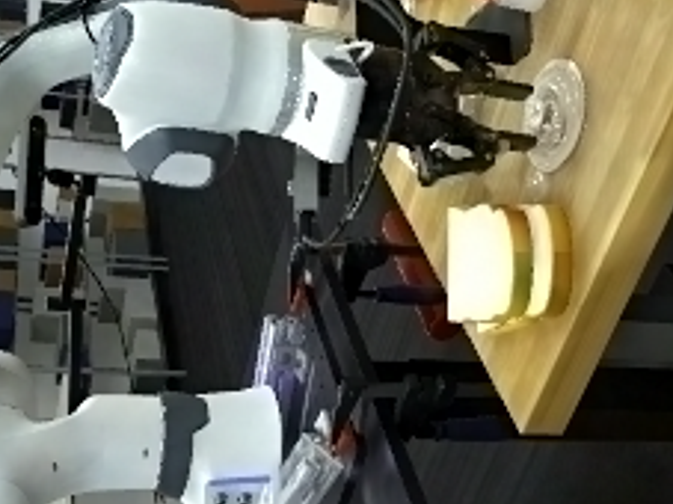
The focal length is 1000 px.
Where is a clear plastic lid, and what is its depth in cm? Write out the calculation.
Location: (564, 102)
Edges: (554, 59), (554, 174)
Size in pixels = 174 - 59 = 115 px
Real size ≈ 9.9 cm
Depth = focal length × real size / size in pixels = 1000 × 9.9 / 115 = 86.1 cm
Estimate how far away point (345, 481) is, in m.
1.119
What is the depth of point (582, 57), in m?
0.825
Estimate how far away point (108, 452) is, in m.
1.147
